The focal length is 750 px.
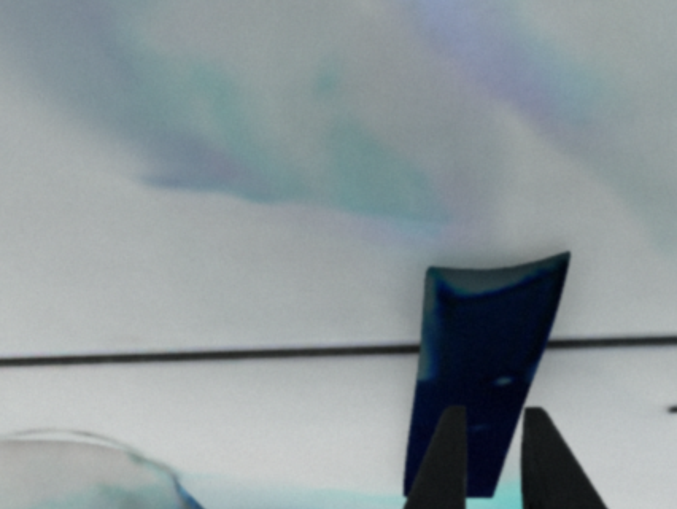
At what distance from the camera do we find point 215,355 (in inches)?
5.88

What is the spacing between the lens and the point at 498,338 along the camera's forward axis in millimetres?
128

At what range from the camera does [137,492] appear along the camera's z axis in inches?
7.31

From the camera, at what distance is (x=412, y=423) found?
0.156 m

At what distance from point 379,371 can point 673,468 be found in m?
0.083

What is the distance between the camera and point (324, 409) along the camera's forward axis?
0.163 metres

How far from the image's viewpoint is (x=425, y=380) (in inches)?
5.58

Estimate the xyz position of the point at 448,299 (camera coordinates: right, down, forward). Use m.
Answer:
(0.019, 0.008, 0.122)

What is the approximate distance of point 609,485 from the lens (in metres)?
0.183

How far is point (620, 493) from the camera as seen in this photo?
187mm

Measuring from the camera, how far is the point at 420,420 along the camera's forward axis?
0.155 m

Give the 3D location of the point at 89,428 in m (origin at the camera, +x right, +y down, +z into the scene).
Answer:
(-0.055, 0.041, 0.180)

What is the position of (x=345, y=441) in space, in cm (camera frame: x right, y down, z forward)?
(0.3, 4.4, 17.5)
